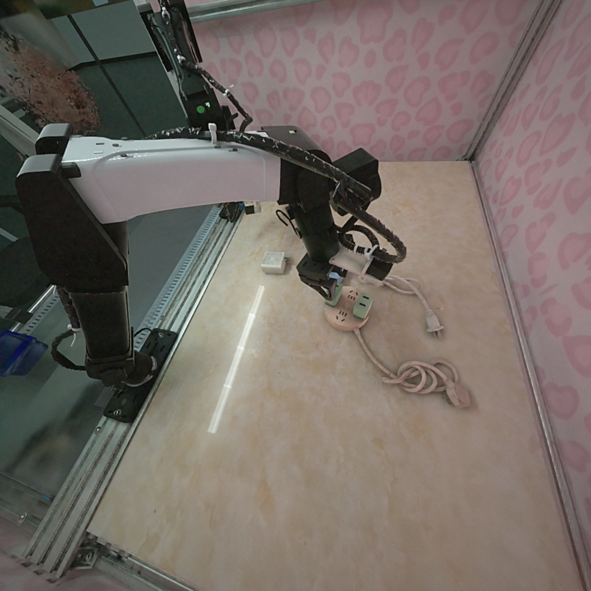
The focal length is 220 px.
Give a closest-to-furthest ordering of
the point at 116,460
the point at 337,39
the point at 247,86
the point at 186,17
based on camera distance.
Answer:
the point at 116,460 → the point at 186,17 → the point at 337,39 → the point at 247,86

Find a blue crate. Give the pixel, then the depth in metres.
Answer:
[21, 360], 0.524 metres

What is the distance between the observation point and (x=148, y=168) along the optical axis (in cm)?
19.4

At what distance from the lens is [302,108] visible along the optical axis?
0.790 meters

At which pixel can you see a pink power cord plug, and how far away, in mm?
(457, 390), 373 mm

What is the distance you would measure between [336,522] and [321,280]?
37.5 cm

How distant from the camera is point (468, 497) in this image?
33.0 centimetres

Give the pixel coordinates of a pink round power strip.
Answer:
[339,315]

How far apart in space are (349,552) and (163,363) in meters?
0.477

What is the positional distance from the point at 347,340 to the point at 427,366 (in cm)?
15.2

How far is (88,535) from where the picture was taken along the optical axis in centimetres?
38.5

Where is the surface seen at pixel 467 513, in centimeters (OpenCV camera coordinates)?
(25.0, 31.7, 32.2)

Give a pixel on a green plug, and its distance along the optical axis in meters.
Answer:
(358, 309), 0.434 meters

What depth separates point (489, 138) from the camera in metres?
0.699

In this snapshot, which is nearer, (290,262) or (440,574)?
(440,574)

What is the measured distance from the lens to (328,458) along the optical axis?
37.8 cm

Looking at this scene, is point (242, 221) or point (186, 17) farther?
point (242, 221)

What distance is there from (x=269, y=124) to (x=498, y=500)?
117.3 centimetres

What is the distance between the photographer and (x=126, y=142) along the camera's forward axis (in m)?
0.198

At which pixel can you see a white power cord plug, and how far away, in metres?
(433, 327), 0.445 metres

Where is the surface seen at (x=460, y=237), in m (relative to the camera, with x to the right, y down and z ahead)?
(0.431, -0.152, 0.577)

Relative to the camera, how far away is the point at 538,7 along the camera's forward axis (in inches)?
19.88
